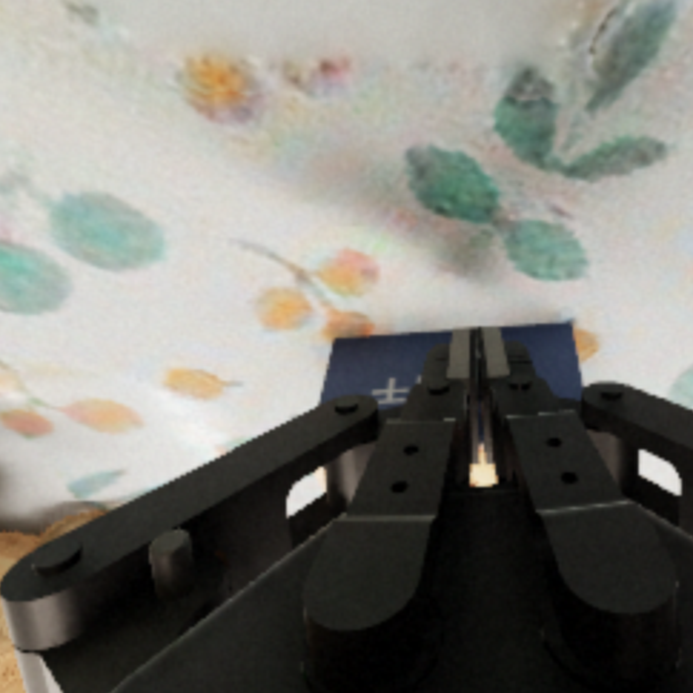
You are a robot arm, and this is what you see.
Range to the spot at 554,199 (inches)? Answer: Approximately 5.6 inches.
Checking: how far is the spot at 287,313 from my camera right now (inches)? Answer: Depth: 7.8 inches.
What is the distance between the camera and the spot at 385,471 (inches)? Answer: It's roughly 3.2 inches from the lens.
